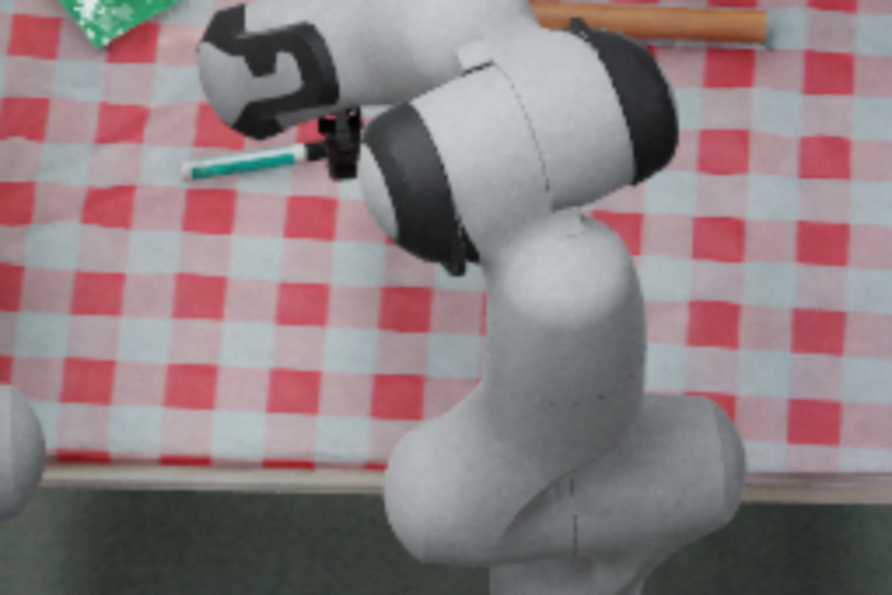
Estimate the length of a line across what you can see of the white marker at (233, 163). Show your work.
Real size ~ 9.9 cm
Edge pixels: (182, 171), (304, 153)
Size in the image = sqrt((304 - 182)**2 + (171 - 153)**2) = 123 px
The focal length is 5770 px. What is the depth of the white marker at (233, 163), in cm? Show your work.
Distance from the camera = focal length * real size / size in the image = 5770 * 9.9 / 123 = 464.4 cm
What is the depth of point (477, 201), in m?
3.809
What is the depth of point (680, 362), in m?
4.537
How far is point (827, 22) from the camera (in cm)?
470.4
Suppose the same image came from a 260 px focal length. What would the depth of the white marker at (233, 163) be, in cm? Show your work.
Distance from the camera = focal length * real size / size in the image = 260 * 9.9 / 123 = 20.9 cm
